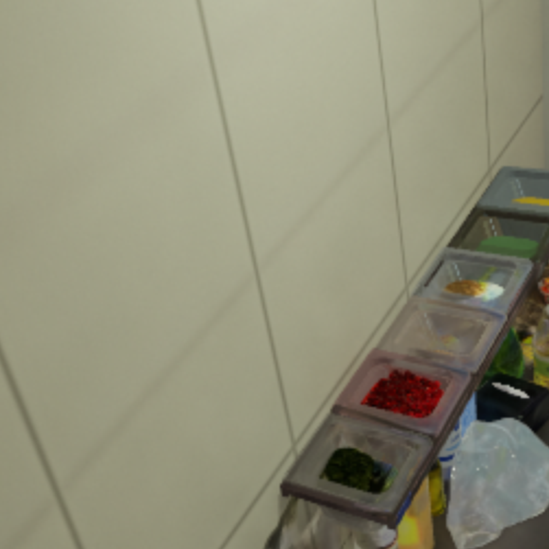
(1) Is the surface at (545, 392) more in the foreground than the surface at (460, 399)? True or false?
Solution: False
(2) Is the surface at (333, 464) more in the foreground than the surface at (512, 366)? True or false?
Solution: True
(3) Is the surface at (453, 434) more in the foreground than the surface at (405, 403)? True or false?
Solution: False
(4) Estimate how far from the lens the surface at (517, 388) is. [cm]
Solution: 212 cm
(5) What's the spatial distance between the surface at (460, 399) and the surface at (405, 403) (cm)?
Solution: 9 cm
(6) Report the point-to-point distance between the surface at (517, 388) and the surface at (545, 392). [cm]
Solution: 6 cm
